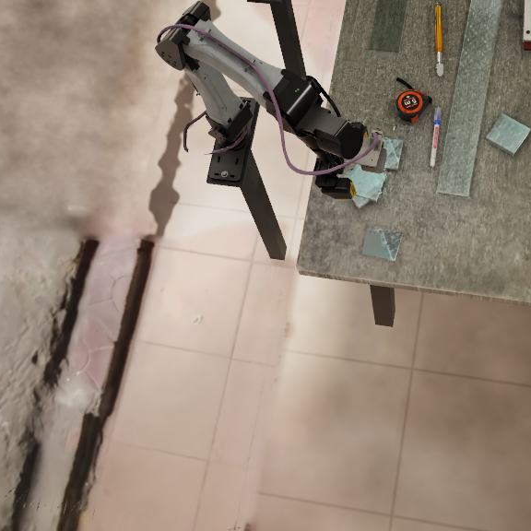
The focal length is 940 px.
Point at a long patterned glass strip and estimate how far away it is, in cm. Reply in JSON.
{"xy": [459, 159], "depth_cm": 197.6}
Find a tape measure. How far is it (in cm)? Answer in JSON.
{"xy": [407, 99], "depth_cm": 200.0}
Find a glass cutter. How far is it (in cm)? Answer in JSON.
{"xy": [438, 52], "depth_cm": 205.4}
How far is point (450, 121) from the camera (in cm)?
200.6
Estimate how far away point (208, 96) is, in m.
1.823
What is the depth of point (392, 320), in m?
2.584
